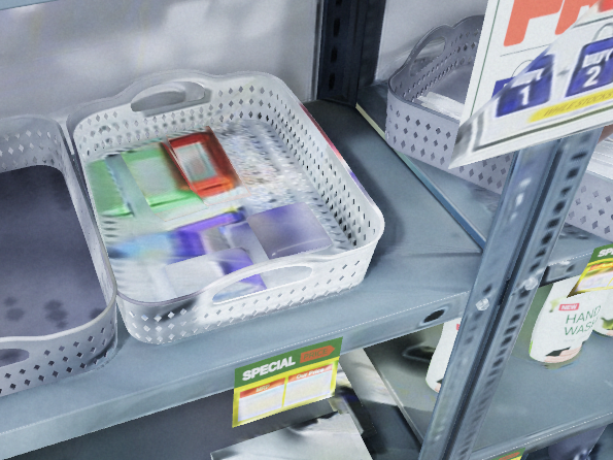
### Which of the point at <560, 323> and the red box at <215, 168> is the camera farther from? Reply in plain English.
Checking the point at <560, 323> against the red box at <215, 168>, the farther from the camera turns out to be the point at <560, 323>.

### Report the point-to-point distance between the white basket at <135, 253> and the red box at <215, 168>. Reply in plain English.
The red box at <215, 168> lies at a distance from the white basket at <135, 253> of about 15.8 centimetres.

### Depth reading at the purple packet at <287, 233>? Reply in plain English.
The purple packet at <287, 233> sits 73.1 centimetres from the camera.

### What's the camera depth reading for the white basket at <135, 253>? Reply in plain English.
Seen from the camera, the white basket at <135, 253> lies at a depth of 72.7 centimetres.

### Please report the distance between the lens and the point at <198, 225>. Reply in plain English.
Along the camera's viewing axis, the point at <198, 225> is 76.4 centimetres out.

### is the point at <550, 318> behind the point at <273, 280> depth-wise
yes

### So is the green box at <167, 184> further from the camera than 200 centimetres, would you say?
no

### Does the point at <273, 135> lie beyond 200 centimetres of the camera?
no

